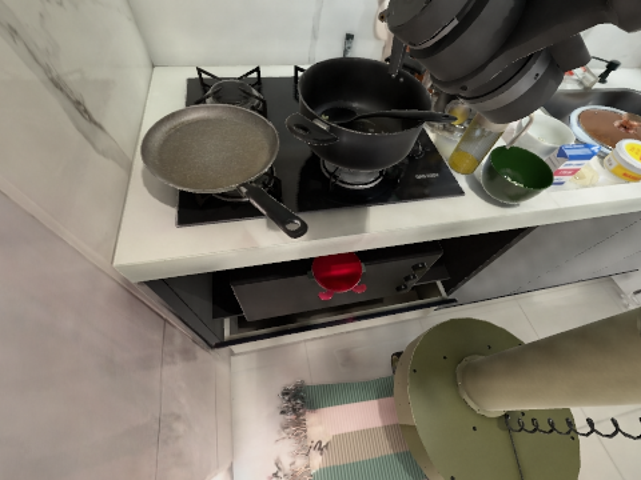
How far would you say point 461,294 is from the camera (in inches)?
41.53

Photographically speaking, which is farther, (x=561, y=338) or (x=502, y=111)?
(x=561, y=338)

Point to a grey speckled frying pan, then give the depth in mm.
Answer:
(215, 166), 487 mm

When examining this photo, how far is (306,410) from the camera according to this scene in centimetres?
117.2

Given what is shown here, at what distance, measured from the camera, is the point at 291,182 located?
1.809 ft

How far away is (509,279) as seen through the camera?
1021mm

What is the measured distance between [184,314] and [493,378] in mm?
873

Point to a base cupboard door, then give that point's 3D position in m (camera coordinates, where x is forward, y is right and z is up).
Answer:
(542,244), at (0.775, 0.627, -0.014)

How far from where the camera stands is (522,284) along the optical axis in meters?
1.139

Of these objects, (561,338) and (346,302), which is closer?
(561,338)

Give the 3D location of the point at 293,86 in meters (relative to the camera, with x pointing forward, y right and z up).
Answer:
(0.737, -0.072, 0.408)

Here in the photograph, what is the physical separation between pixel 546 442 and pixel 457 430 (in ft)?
0.969

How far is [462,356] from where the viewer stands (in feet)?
3.315

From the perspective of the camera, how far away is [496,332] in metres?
1.070

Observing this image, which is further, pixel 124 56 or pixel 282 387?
pixel 282 387

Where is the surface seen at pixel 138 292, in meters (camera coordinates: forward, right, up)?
(0.498, -0.324, -0.094)

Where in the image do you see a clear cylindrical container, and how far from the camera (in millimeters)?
(472, 142), 550 millimeters

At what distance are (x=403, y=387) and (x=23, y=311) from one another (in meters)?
1.019

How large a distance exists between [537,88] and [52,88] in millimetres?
523

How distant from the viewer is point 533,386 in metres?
0.674
